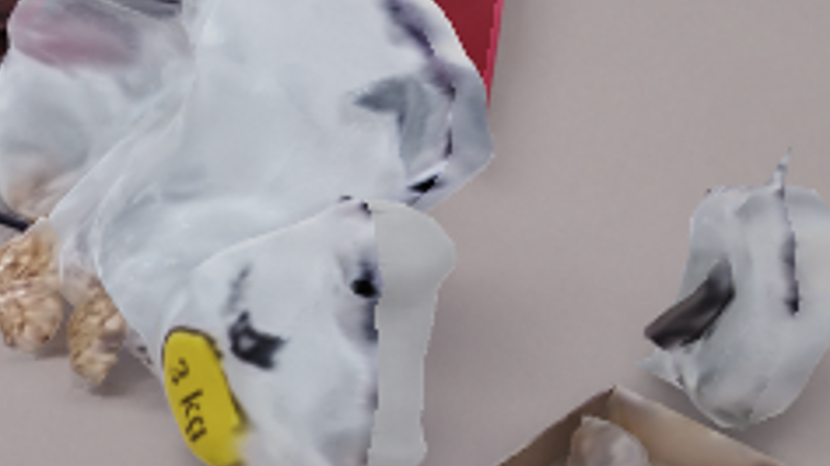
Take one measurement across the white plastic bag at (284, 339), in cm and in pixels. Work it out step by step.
True size ≈ 18.7 cm
Edges: (158, 320), (423, 360)
Size in pixels = √((423 − 158)² + (360 − 320)²) = 268 px
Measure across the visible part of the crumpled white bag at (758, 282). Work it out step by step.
True size ≈ 16.3 cm
Edges: (690, 395), (815, 190)
Size in pixels = √((815 − 690)² + (395 − 190)²) = 240 px
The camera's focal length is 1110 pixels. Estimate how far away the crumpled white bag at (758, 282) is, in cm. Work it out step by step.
Distance from the camera = focal length × true size / size in pixels = 1110 × 16.3 / 240 = 75.4 cm
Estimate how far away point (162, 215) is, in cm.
77.5
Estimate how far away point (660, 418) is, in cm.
77.5
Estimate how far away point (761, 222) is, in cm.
69.8
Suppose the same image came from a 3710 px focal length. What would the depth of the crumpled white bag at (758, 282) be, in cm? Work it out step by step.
Distance from the camera = focal length × true size / size in pixels = 3710 × 16.3 / 240 = 252.0 cm
